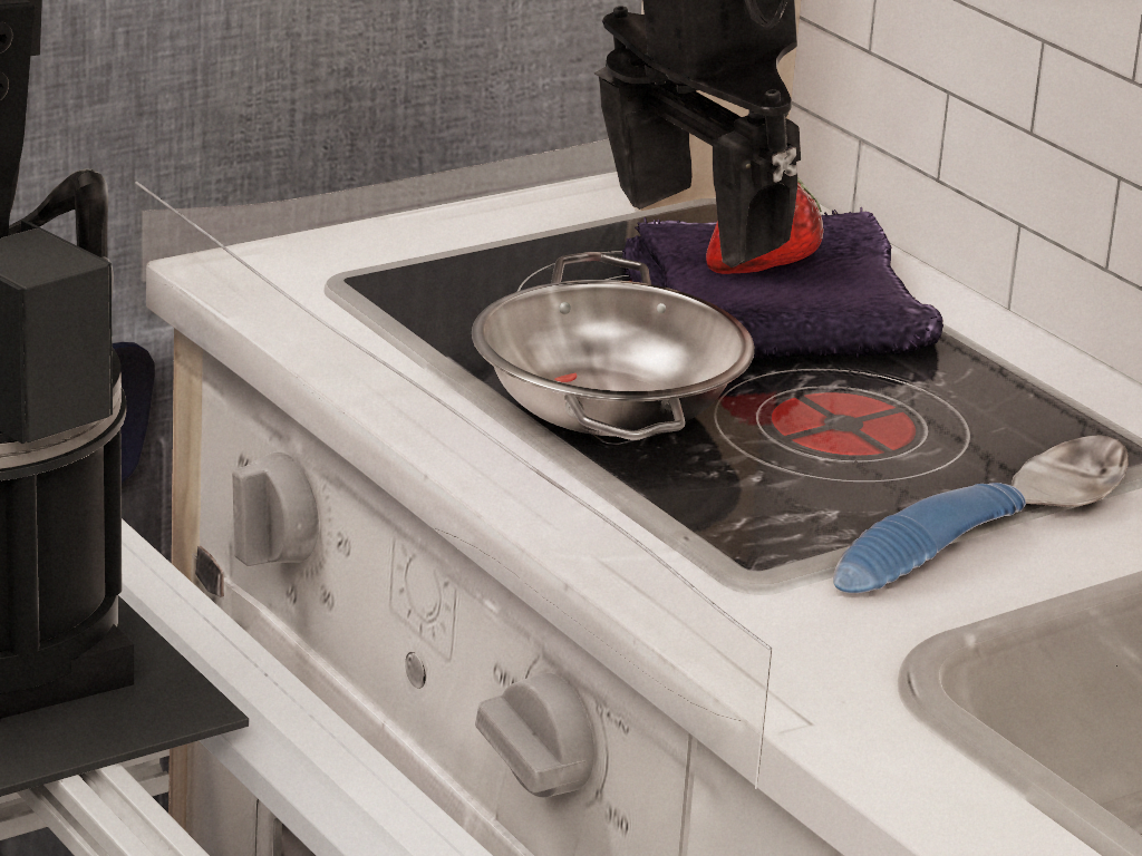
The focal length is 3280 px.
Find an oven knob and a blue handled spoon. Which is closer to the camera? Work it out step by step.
Oven knob: at (286, 493), depth: about 120.9 cm
Blue handled spoon: at (930, 521), depth: about 107.5 cm
Compare the depths: 107.5 < 120.9
Closer to the camera: blue handled spoon
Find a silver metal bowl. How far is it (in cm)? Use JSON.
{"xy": [650, 365], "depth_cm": 118.9}
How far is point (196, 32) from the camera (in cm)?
133.8
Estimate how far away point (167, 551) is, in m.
1.436
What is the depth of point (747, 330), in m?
1.205
